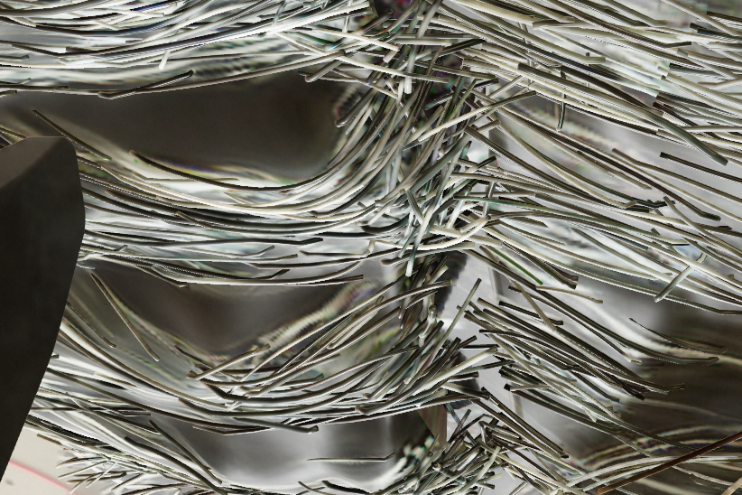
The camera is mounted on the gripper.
Q1. Check: pixel 202,324 lies to the left of the end effector?
A1. yes

Q2. For alignment with pixel 646,464, how should the TCP move sideways and vertically in the tool frame? A rough figure will do.
A2. right by 0.08 metres, then down by 0.22 metres

Q3. How far ahead along the tool axis is pixel 286,283 from the TCP? A rough figure will do.
A3. 0.20 metres

Q4. I need the approach-axis distance from the fingertips to pixel 202,324. A rough figure will do.
A4. 0.22 metres

Q5. What advance is still needed to bring the fingertips level with pixel 646,464? A rough figure will do.
A5. 0.20 metres

Q6. What's the end-effector-frame vertical offset between the gripper's line and pixel 286,283? A rough figure will do.
A6. down by 0.15 metres

